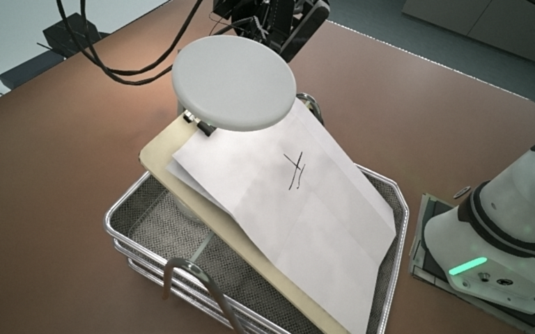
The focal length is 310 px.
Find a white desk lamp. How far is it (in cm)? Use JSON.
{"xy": [260, 98], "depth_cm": 27.7}
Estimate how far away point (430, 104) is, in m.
0.90
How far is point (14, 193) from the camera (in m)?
0.56
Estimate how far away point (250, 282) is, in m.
0.40
